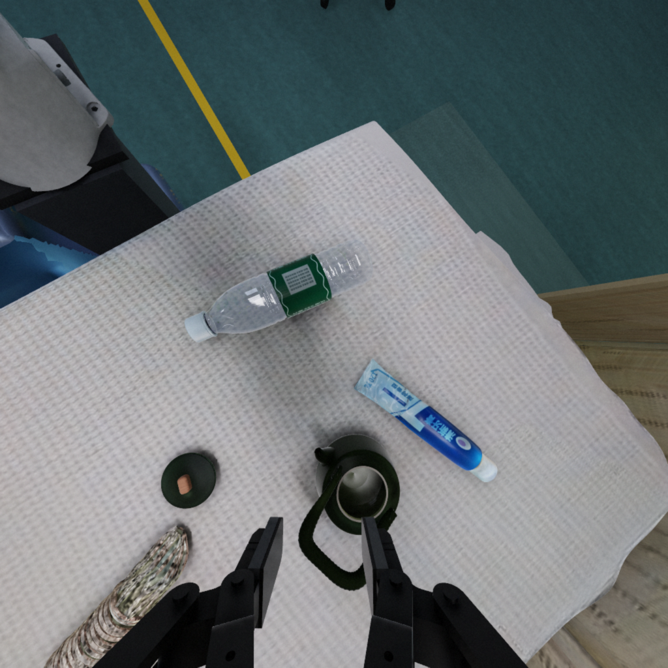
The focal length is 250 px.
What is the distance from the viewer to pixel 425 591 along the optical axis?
0.096m

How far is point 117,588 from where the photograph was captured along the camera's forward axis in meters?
0.256

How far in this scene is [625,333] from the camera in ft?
2.594

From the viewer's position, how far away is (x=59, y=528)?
11.06 inches

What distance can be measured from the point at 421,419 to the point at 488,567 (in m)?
0.214

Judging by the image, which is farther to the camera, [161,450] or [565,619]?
[565,619]

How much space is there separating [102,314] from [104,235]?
0.202 m

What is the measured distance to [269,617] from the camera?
11.39 inches

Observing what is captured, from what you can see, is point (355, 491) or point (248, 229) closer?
point (355, 491)

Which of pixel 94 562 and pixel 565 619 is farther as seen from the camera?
pixel 565 619

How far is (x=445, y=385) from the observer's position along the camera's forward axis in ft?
1.135

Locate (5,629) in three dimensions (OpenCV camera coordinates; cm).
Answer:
(-35.4, 31.8, 26.5)

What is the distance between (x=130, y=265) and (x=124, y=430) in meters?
0.210

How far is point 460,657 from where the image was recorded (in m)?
0.081

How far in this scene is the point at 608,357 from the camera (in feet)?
2.836

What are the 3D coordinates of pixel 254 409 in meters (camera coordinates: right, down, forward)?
(-0.103, 0.097, 0.318)

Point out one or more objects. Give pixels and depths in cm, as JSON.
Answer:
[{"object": "dark green teapot lid", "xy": [181, 486], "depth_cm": 27.3}, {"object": "clear plastic bottle", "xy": [248, 296], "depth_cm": 27.3}]

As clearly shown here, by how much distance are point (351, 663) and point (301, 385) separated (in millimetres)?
330
